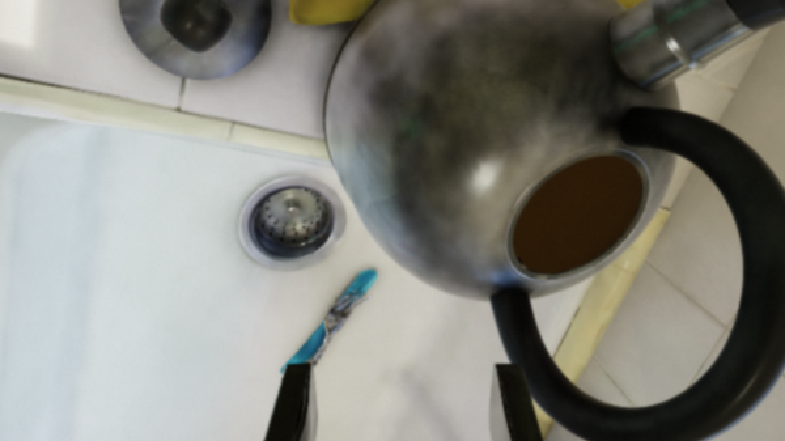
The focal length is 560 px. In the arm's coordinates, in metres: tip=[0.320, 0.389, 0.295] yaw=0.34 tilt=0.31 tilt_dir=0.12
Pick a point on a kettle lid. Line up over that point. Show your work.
Kettle lid: at (166, 9)
Where the gripper would land: (288, 104)
Offset right in the picture: about -0.055 m
Offset up in the picture: about 0.067 m
Picture right, in the arm's axes = (cos(yaw), sin(yaw)) = (cos(0.34), sin(0.34)) = (0.943, 0.333)
Picture up, in the arm's axes = (-sin(yaw), cos(yaw)) = (-0.333, 0.943)
Move = offset right * picture right + offset up * picture up = -0.055 * (0.943, 0.333) + 0.067 * (-0.333, 0.943) = (-0.074, 0.045) m
Goal = tip + move = (0.320, 0.389) + (-0.074, 0.045) = (0.246, 0.434) m
Length of the move = sqrt((-0.074)^2 + 0.045^2) = 0.087 m
Lined up to begin with (within 0.02 m)? 0.087 >= 0.02, so no
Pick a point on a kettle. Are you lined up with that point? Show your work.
Kettle: at (487, 87)
Where the gripper would land: (288, 104)
Offset right in the picture: about 0.072 m
Offset up in the picture: about 0.040 m
Picture right, in the arm's axes = (cos(yaw), sin(yaw)) = (cos(0.34), sin(0.34)) = (0.943, 0.333)
Picture up, in the arm's axes = (-sin(yaw), cos(yaw)) = (-0.333, 0.943)
Move = offset right * picture right + offset up * picture up = 0.072 * (0.943, 0.333) + 0.040 * (-0.333, 0.943) = (0.055, 0.062) m
Goal = tip + move = (0.320, 0.389) + (0.055, 0.062) = (0.375, 0.451) m
Length of the move = sqrt(0.055^2 + 0.062^2) = 0.083 m
Lined up (within 0.02 m)? 0.083 >= 0.02, so no
